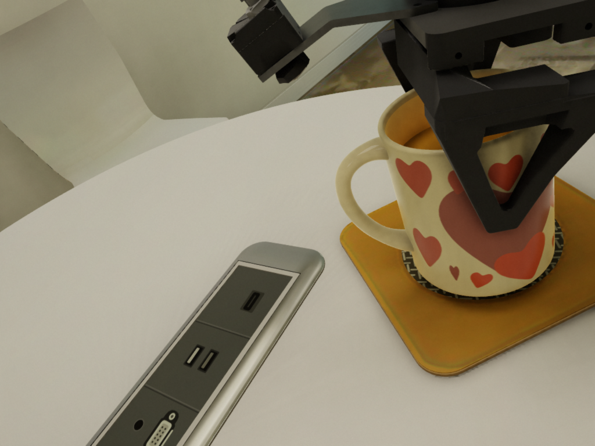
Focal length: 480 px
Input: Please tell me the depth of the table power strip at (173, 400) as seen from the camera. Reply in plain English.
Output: Along the camera's viewing axis, the table power strip at (173, 400) is 29.9 centimeters out.
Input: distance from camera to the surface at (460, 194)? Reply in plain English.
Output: From where the picture was taken, the surface at (460, 194) is about 22.1 centimeters away.
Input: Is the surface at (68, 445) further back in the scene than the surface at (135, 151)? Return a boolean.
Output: False
